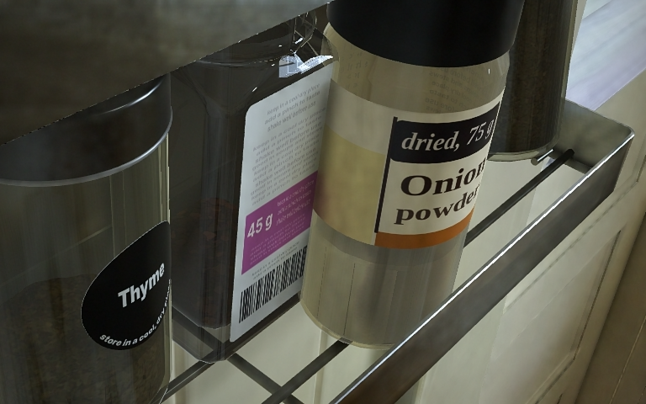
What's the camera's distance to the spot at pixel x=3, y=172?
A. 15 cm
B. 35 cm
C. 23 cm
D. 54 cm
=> A
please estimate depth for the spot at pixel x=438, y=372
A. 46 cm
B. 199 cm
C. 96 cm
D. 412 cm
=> A
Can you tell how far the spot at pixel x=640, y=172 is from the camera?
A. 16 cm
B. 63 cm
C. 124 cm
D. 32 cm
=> C
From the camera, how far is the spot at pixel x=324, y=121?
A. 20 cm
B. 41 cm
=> A
